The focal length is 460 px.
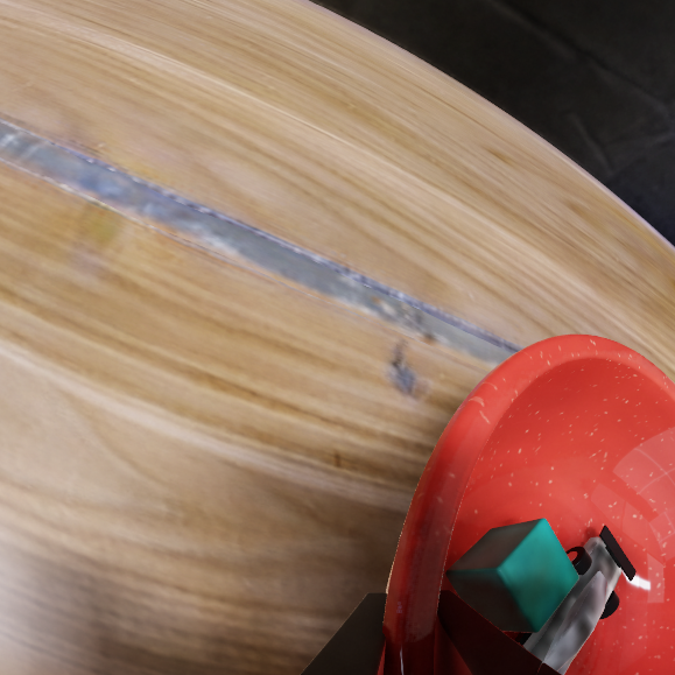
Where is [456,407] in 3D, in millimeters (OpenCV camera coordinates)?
(49, 30, 187)

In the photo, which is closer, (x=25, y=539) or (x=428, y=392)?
(x=25, y=539)

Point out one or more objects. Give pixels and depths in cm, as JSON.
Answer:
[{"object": "small green cube", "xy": [531, 569], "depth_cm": 10.8}]

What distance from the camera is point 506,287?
238mm

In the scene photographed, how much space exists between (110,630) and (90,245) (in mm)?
127

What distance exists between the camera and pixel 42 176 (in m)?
0.151

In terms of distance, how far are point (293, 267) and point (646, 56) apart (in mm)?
375

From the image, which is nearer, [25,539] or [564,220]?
[25,539]

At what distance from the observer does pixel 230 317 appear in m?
0.162

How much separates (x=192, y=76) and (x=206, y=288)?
0.432 feet

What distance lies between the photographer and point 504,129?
13.16 inches

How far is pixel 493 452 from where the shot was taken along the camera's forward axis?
0.455 feet

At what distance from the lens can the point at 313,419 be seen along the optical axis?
159 mm

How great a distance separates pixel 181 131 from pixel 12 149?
79 mm

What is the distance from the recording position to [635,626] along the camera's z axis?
0.132m

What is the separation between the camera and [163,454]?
132 millimetres

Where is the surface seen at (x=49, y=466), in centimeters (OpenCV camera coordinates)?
(-8.5, 3.9, 11.5)

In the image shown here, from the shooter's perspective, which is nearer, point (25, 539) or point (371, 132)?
point (25, 539)
